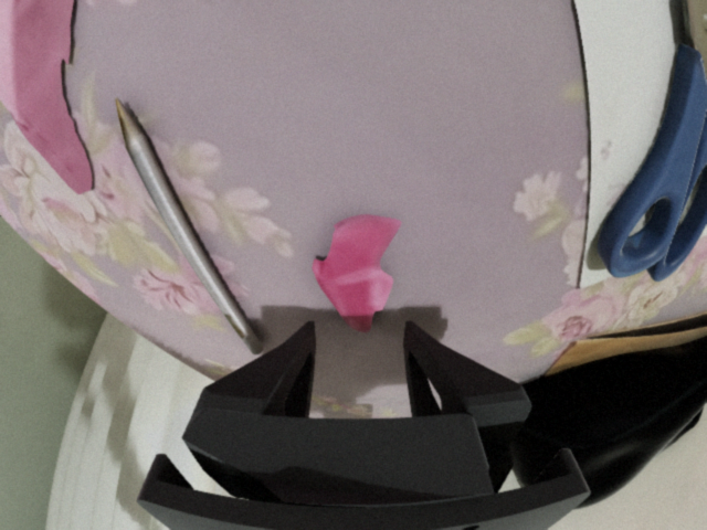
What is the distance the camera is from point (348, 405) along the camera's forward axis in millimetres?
278

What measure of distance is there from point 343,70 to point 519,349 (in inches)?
8.15

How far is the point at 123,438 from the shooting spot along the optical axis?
0.680 m

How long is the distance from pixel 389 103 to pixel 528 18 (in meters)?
0.050

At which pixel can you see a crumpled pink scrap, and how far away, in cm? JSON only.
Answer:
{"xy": [355, 276], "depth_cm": 13.4}

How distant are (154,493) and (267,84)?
0.107m

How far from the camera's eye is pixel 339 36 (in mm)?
72

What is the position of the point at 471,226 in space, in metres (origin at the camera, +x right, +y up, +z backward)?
(0.046, 0.015, -0.122)

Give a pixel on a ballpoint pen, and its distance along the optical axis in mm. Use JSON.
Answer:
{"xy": [208, 279], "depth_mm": 132}

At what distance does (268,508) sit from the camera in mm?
48

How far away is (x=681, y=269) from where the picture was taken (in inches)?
5.59

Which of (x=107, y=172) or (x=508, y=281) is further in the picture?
(x=508, y=281)

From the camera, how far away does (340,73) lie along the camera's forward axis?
0.262ft

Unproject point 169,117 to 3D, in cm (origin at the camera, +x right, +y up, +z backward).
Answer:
(-6.0, 4.8, -8.6)

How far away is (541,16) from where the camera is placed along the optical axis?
0.061 meters

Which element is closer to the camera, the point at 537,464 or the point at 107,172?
the point at 107,172

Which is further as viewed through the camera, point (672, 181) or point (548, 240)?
point (548, 240)

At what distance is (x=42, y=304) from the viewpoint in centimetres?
93.7
